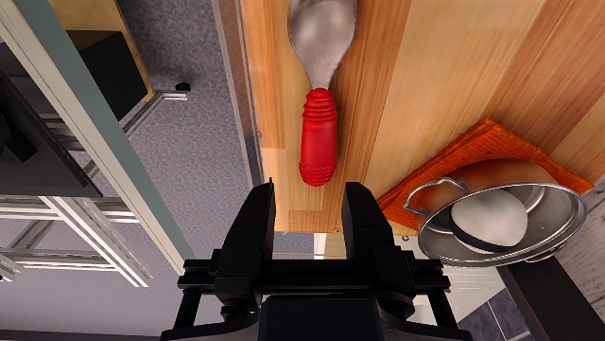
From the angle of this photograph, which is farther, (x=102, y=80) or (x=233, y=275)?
(x=102, y=80)

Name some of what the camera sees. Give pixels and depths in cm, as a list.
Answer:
- red handled spoon (319, 32): 12.6 cm

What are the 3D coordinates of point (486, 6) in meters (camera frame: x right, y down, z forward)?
(0.085, -0.076, 0.117)

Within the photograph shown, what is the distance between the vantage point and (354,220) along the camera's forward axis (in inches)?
4.15

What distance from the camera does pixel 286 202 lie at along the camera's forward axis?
0.721ft

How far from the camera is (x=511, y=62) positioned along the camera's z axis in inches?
5.27

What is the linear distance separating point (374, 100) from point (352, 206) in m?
0.073

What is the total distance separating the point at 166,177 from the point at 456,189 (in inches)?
44.70

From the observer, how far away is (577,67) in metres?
0.135

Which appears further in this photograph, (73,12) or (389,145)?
(73,12)

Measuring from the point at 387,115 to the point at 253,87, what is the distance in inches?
3.26

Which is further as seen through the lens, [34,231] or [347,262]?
[34,231]

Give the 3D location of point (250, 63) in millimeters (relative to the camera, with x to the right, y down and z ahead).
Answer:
(-28, -58, 139)

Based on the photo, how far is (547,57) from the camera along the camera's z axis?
5.18 inches

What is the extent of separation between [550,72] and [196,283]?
0.660ft

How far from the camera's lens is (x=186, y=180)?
3.557 feet

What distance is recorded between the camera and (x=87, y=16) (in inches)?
23.10

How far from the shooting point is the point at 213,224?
130.7cm
